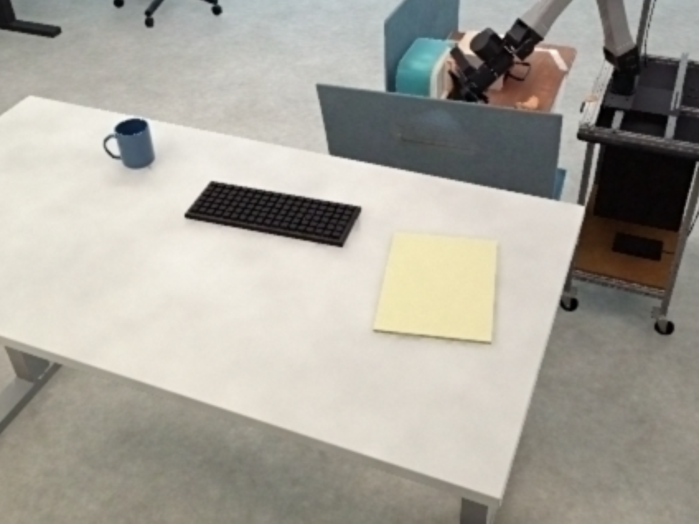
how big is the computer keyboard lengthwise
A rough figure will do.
0.4 meters
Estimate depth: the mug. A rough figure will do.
1.9 meters
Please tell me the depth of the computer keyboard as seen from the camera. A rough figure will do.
1.7 meters
